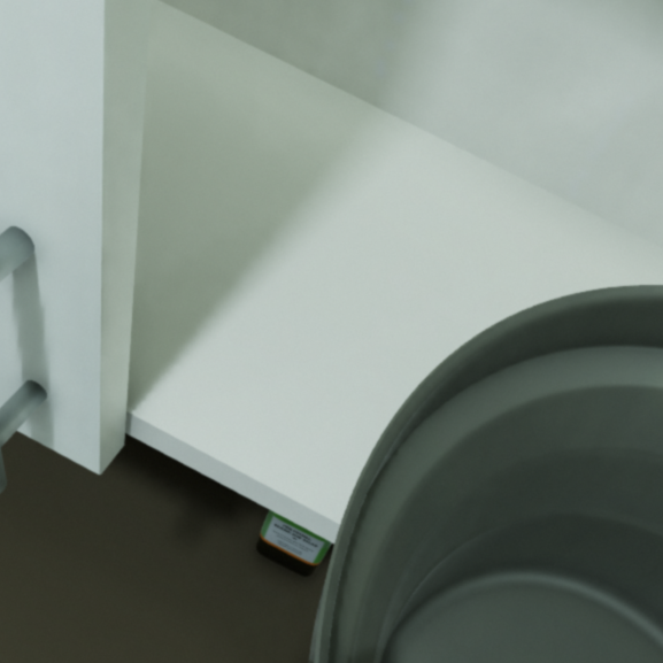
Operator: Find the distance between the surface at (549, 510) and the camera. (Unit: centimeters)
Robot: 22.9 centimeters
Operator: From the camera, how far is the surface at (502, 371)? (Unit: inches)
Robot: 7.5 inches
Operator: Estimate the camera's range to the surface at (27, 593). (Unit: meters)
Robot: 0.677 meters
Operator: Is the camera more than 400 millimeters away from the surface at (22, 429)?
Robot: No
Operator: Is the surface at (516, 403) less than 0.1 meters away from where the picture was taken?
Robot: No
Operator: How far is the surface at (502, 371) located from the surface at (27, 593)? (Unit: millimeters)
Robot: 647 millimeters
